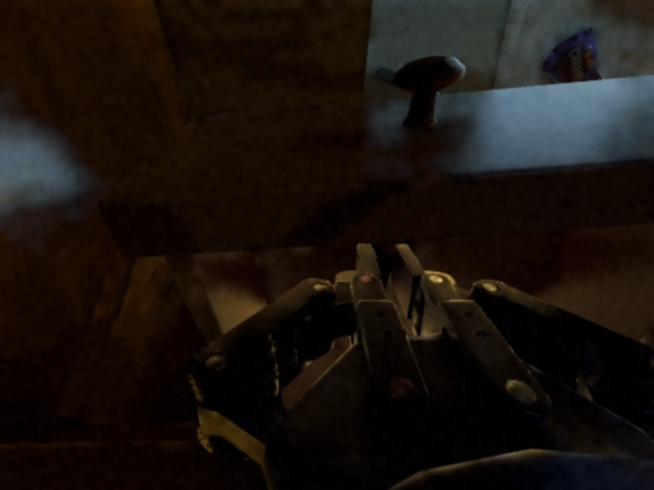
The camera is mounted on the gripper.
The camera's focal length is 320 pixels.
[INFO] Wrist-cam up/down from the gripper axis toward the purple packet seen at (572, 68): Up.
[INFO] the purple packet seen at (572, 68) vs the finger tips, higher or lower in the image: Higher.
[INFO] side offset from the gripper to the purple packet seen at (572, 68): Right by 233 mm.
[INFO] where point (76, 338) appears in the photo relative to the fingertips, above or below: Below.
